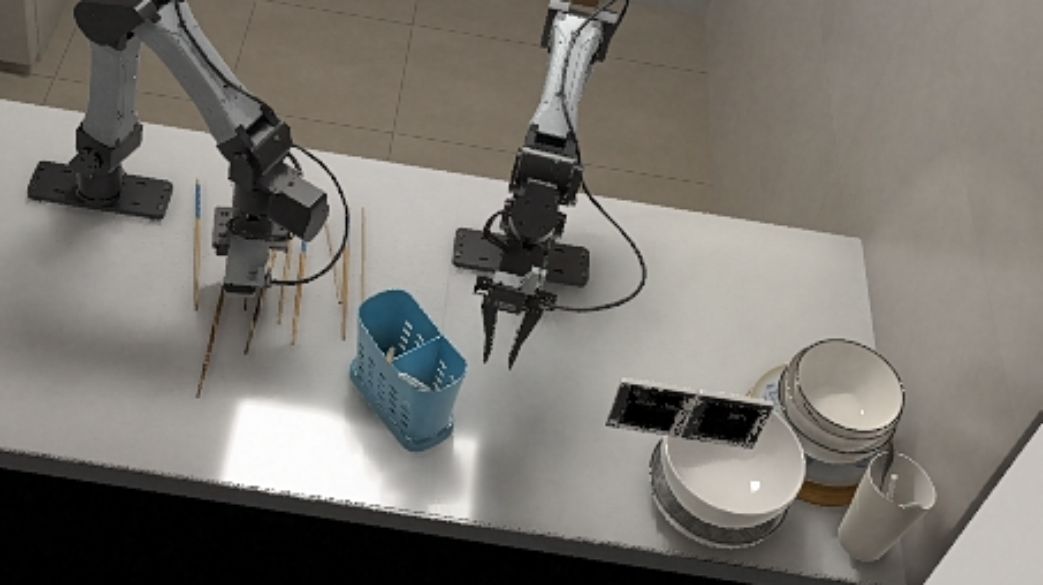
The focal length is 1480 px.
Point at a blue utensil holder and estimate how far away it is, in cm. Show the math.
Pixel: (390, 305)
Edge pixels: (359, 306), (450, 416)
Apparent span = √((450 − 359)² + (416 − 306)²) = 143 px
Physical span ≈ 18.4 cm
Depth = focal length × physical span / apparent span = 1480 × 18.4 / 143 = 190.4 cm
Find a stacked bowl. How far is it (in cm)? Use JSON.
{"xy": [825, 374], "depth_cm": 198.8}
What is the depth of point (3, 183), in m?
2.14
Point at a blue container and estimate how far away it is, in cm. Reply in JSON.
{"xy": [429, 441], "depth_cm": 191.4}
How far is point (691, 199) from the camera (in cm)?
345.9
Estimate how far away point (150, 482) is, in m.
1.86
